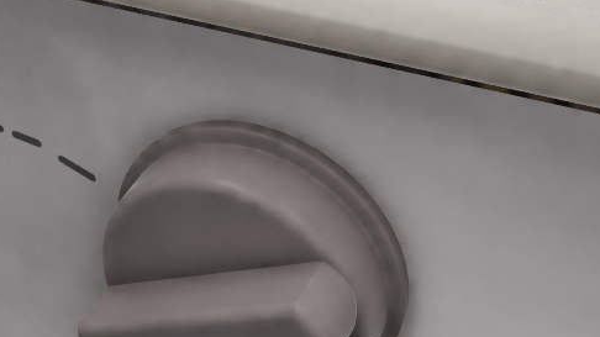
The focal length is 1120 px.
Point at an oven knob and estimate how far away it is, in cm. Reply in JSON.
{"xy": [190, 259], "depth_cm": 14.8}
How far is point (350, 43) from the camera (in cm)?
12.1
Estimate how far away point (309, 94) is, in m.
0.14
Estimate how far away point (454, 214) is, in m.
0.14
